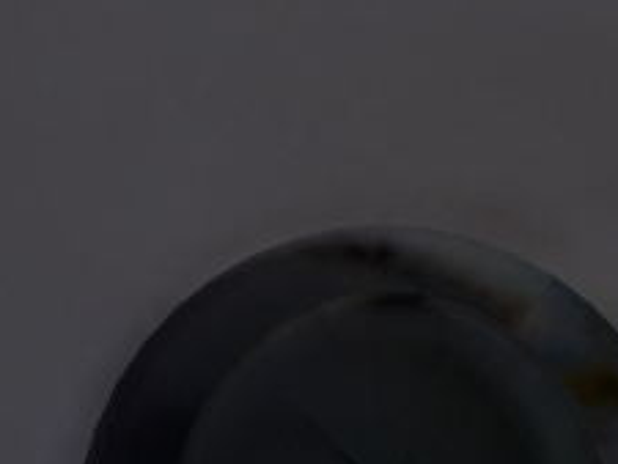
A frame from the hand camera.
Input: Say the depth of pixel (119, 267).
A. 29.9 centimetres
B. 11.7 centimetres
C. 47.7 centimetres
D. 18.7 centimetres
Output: B
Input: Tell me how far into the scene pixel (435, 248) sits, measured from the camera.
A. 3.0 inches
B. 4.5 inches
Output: B
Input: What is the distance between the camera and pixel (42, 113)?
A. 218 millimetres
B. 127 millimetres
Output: B
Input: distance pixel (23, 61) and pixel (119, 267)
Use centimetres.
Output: 3.0 centimetres
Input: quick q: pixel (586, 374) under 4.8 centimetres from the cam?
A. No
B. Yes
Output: A
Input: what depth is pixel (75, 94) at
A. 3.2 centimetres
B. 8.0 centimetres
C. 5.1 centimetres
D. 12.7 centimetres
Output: D
